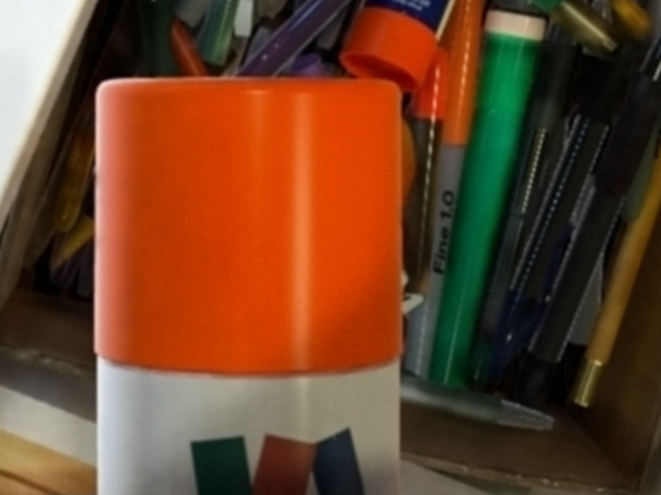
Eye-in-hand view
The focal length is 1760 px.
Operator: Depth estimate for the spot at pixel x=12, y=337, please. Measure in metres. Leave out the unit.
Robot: 0.524
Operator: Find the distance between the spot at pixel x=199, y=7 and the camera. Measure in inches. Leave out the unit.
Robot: 21.2
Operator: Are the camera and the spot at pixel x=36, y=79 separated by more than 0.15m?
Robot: Yes.
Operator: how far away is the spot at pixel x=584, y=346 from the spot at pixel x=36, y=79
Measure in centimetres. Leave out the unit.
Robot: 39.8
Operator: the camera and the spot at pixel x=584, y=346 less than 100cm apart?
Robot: Yes.
